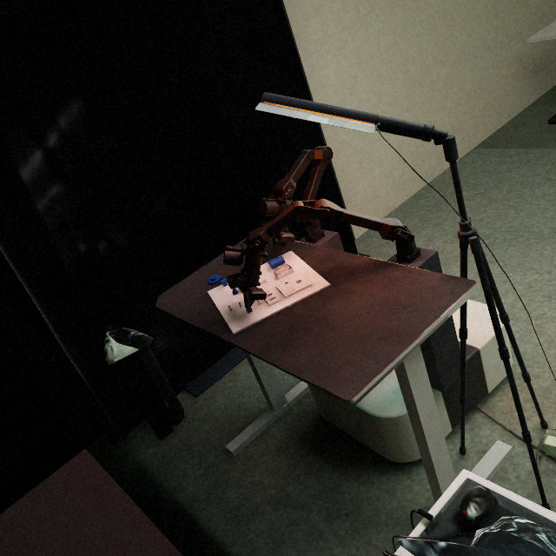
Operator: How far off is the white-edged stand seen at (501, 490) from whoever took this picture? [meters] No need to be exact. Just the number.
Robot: 1.3
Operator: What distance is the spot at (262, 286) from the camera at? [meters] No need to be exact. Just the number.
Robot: 2.2
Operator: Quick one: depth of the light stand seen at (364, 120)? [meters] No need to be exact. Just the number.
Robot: 1.7
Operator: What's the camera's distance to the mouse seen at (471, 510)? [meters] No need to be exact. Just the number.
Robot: 1.3
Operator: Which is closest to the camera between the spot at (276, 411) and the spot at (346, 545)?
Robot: spot at (346, 545)
